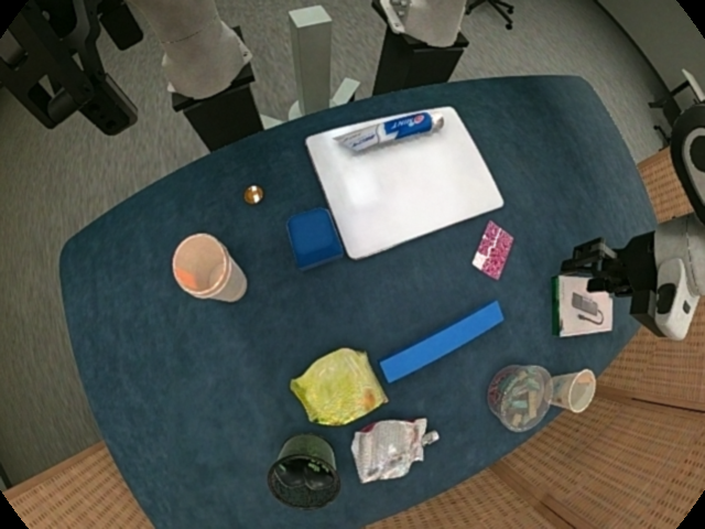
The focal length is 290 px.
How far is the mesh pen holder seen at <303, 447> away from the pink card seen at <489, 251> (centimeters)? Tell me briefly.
Approximately 40.6 cm.
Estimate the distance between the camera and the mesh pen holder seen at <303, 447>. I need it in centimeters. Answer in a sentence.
Its depth is about 31.4 cm.
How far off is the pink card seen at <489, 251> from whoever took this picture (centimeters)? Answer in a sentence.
It's about 43.9 cm away.
